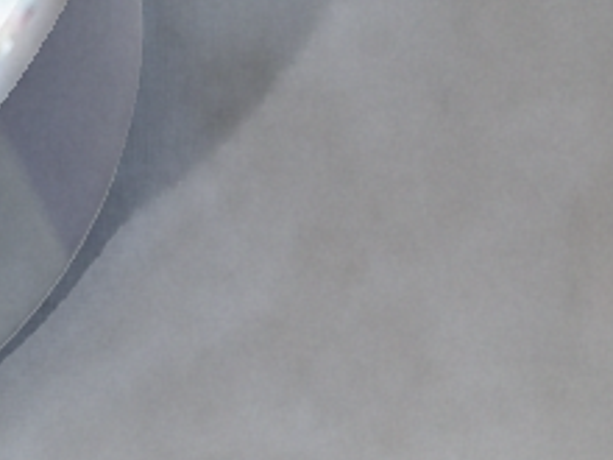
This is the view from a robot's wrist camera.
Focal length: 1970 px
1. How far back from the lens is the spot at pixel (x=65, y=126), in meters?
0.148 meters, roughly.
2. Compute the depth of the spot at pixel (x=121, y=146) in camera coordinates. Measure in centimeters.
17.0 centimeters or so.
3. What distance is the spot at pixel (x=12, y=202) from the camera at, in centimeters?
I'd estimate 14.6 centimeters.
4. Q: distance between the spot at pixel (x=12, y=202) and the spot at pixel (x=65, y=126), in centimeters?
My estimate is 0.7 centimeters.
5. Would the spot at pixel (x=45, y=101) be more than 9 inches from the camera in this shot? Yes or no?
no
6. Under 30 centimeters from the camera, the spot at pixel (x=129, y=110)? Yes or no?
yes
